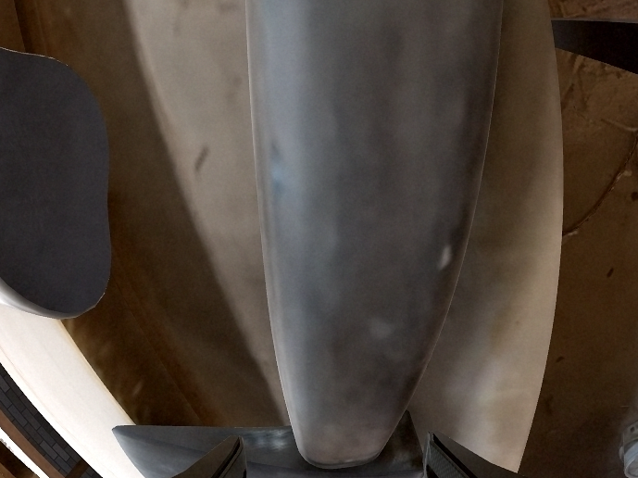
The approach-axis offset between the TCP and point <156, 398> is 43 mm.
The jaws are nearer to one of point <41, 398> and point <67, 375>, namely point <67, 375>.
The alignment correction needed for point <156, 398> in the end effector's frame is 81 mm left and 12 mm down.
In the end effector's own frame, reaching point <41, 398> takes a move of 204 mm left, 70 mm down and 90 mm forward.
